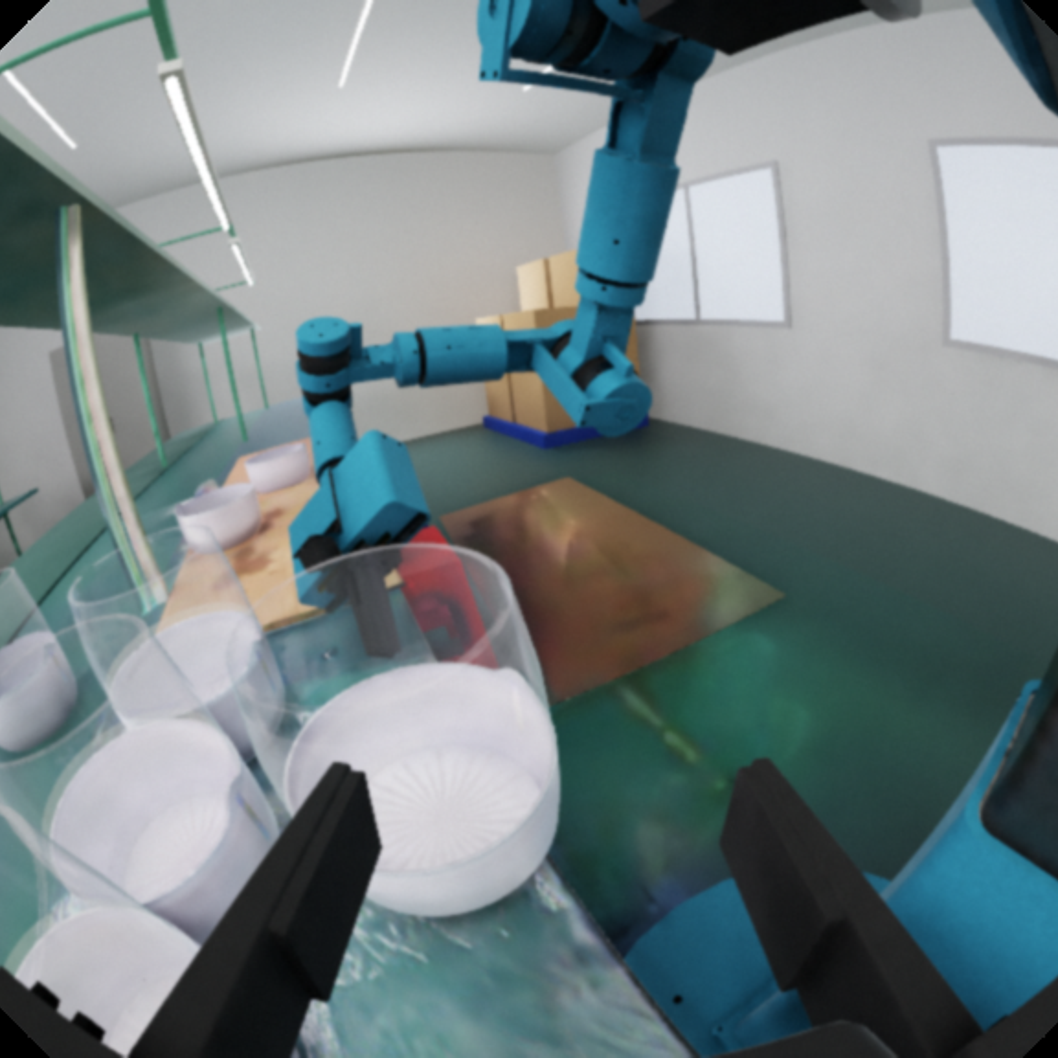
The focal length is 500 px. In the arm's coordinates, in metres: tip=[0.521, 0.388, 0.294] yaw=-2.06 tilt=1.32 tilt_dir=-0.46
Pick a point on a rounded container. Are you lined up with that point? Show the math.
Rounded container: pixel (397, 619)
Going straight down, the gripper lands at: (585, 1005)
Offset right in the picture ≈ -0.102 m
Offset up in the picture ≈ 0.205 m
Picture right, in the arm's axes = (cos(yaw), sin(yaw)) = (cos(-2.06), sin(-2.06)) = (-0.470, -0.883)
Picture up, in the arm's axes = (-sin(yaw), cos(yaw)) = (0.883, -0.470)
Move = offset right × picture right + offset up × picture up = -0.102 × (-0.470, -0.883) + 0.205 × (0.883, -0.470) = (0.229, -0.006) m
Goal = tip + move = (0.521, 0.388) + (0.229, -0.006) = (0.750, 0.382) m
Distance to move = √(0.229² + (-0.006)²) = 0.229 m
Lined up (within 0.02 m)? 0.229 ≥ 0.02, so no
